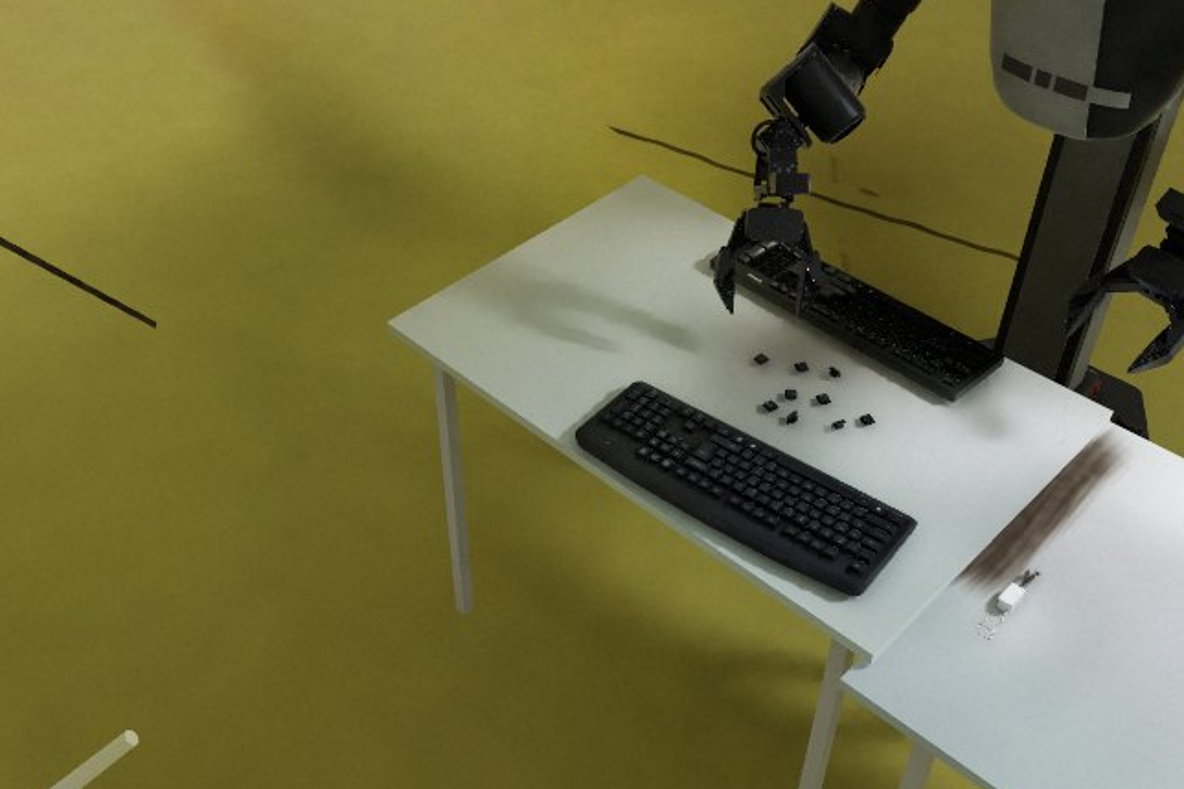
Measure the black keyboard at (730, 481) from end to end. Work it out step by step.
Real size ≈ 44.8 cm
Edge pixels: (595, 413), (889, 562)
Size in the image = √((889 - 595)² + (562 - 413)²) = 330 px
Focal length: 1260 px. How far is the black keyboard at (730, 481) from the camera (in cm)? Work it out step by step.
Depth = focal length × real size / size in the image = 1260 × 44.8 / 330 = 171.1 cm
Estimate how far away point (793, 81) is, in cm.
175.3
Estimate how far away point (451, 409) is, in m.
2.090
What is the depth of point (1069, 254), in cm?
210.9
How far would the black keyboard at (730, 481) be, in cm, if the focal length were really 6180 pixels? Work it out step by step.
Depth = focal length × real size / size in the image = 6180 × 44.8 / 330 = 839.0 cm
